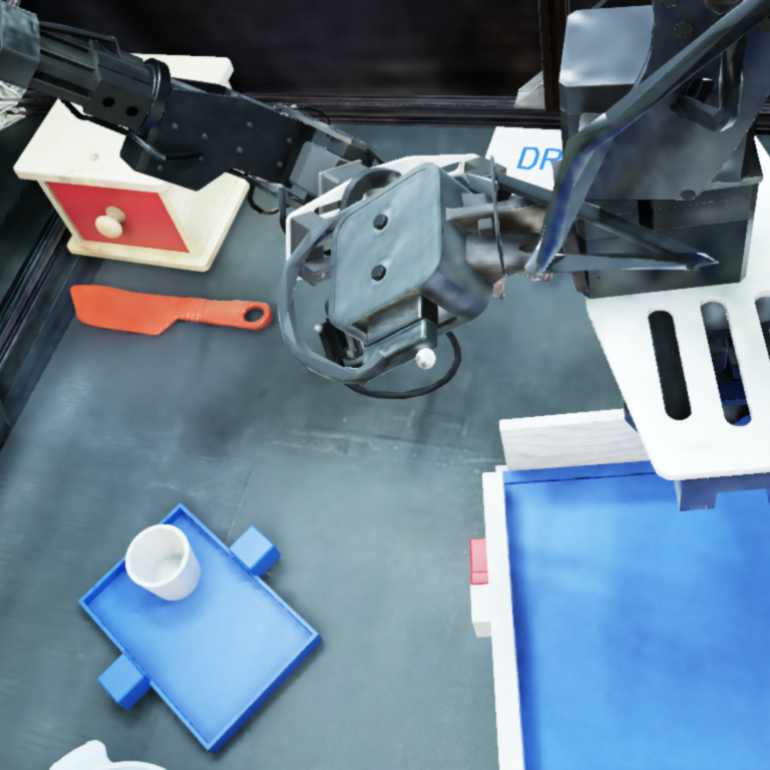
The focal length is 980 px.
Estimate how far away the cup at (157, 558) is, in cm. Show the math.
Physical size ≈ 5.4 cm
Opposite edges: (144, 530), (178, 599)
Apparent size = sqrt((178 - 144)^2 + (599 - 530)^2) = 77 px
Depth = focal length * physical size / apparent size = 980 * 5.4 / 77 = 68.7 cm
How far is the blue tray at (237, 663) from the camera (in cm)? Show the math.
Physical size ≈ 14.4 cm
Opposite edges: (120, 705), (273, 543)
Apparent size = sqrt((273 - 120)^2 + (705 - 543)^2) = 223 px
Depth = focal length * physical size / apparent size = 980 * 14.4 / 223 = 63.3 cm
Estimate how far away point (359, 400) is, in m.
0.743
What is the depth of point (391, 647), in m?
0.633
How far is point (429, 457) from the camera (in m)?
0.701
